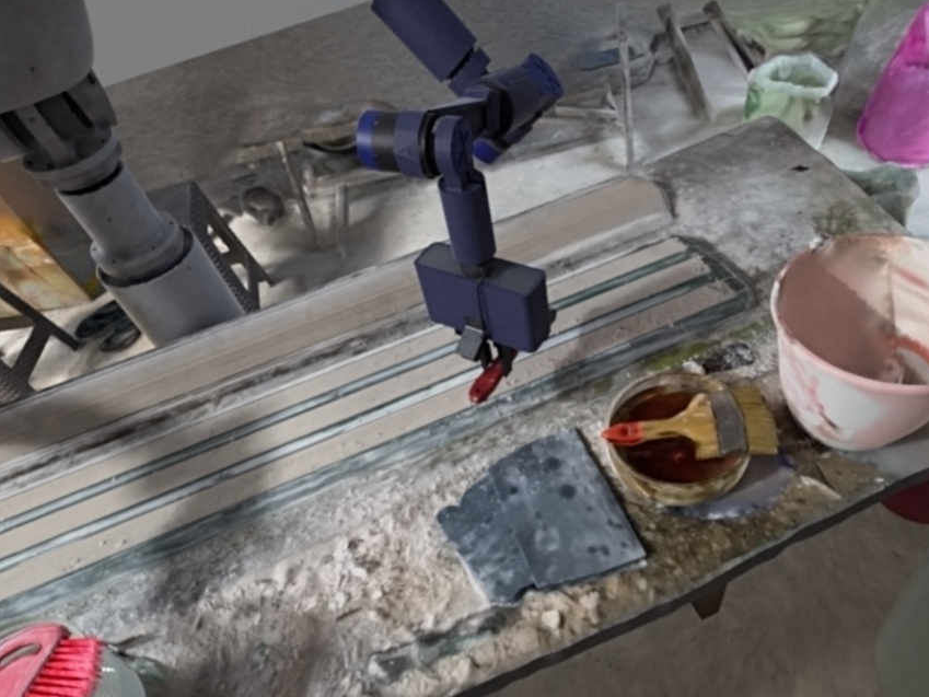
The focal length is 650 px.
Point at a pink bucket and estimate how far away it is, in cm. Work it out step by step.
Position in the image: (898, 294)
Endpoints: (895, 234), (895, 439)
Apparent span = 439 - 234 = 205 px
Physical span ≈ 23.8 cm
Depth = focal length × physical span / apparent span = 650 × 23.8 / 205 = 75.5 cm
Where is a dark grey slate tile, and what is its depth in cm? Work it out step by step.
Position in the image: (557, 514)
Endpoints: (468, 565), (608, 487)
Apparent span = √((608 - 468)² + (565 - 487)²) = 160 px
Physical span ≈ 19.4 cm
Depth = focal length × physical span / apparent span = 650 × 19.4 / 160 = 78.8 cm
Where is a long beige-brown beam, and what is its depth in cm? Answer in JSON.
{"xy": [175, 371], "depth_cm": 99.5}
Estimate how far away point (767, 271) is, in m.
0.995
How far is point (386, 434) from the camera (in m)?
0.874
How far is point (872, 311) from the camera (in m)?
0.809
